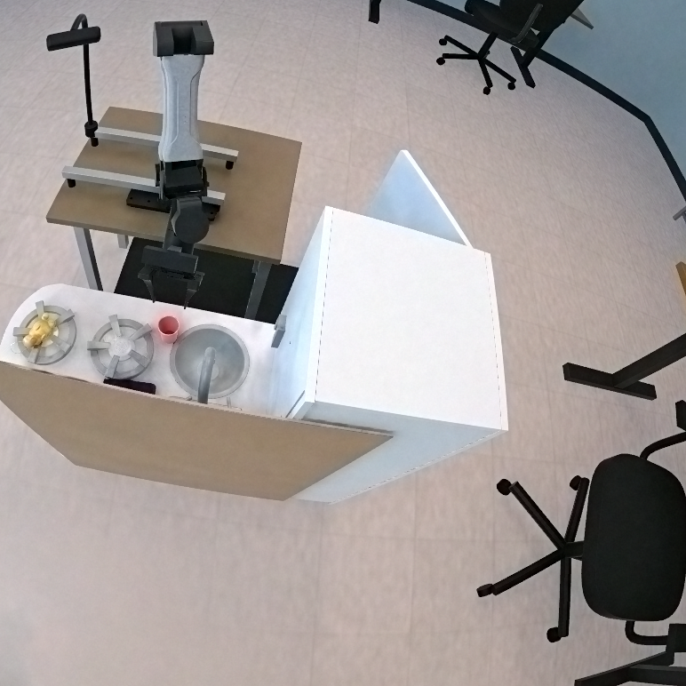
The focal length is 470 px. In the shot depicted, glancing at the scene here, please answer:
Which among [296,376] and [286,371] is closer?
[296,376]

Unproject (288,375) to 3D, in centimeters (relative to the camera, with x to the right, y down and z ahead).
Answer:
(-8.3, 4.9, 71.1)

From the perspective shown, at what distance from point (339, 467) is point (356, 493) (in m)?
0.343

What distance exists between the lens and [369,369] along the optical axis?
59.2cm

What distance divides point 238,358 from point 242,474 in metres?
0.256

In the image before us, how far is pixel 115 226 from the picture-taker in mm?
875

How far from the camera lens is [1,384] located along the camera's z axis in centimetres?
57.1

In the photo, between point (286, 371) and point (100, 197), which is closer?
point (286, 371)

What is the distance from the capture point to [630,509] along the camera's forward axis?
1.107 metres

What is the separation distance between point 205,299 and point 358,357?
105.8 centimetres

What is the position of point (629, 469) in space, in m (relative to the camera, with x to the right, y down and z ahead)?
(0.841, 0.363, 1.165)

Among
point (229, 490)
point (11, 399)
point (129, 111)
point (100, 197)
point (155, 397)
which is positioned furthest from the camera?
point (229, 490)

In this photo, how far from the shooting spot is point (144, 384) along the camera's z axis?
2.782ft

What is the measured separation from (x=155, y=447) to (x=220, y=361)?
9.64 inches

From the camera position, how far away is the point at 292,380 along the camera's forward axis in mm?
660

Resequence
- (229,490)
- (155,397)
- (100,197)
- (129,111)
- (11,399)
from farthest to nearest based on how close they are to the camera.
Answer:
1. (229,490)
2. (129,111)
3. (100,197)
4. (11,399)
5. (155,397)

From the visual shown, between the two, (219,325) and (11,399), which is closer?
(11,399)

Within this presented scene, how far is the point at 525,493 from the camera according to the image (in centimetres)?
146.9

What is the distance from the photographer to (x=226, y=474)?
0.992 m

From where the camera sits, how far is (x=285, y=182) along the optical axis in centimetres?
106.1

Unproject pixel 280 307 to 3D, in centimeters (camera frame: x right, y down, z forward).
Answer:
(-21.4, -12.4, 159.8)

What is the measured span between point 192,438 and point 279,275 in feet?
3.309

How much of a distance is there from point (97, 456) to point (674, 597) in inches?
65.69
